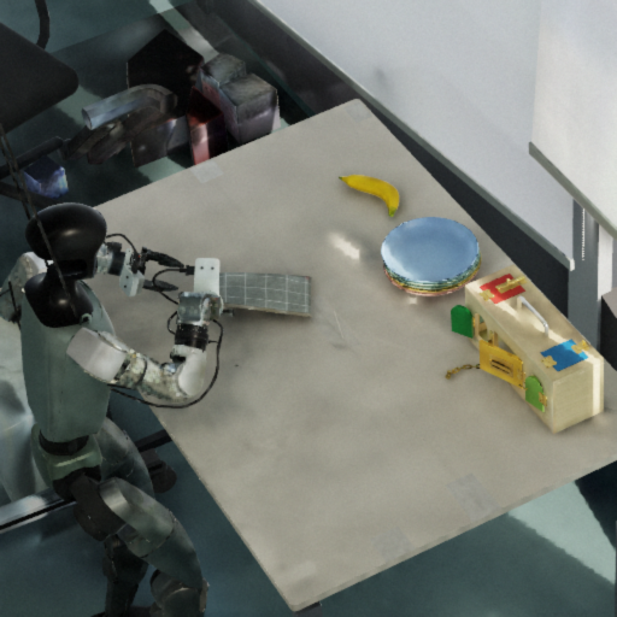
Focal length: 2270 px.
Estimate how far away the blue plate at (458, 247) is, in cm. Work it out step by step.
Actual span ≈ 19.4 cm
Edges: (380, 250), (478, 250)
Span in the image = 478 − 380 = 98 px
Distance from the camera = focal length × actual span ÷ span in the image = 2270 × 19.4 ÷ 98 = 449.4 cm
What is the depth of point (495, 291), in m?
4.295
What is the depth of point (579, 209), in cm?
499.9
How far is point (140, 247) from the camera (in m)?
4.678
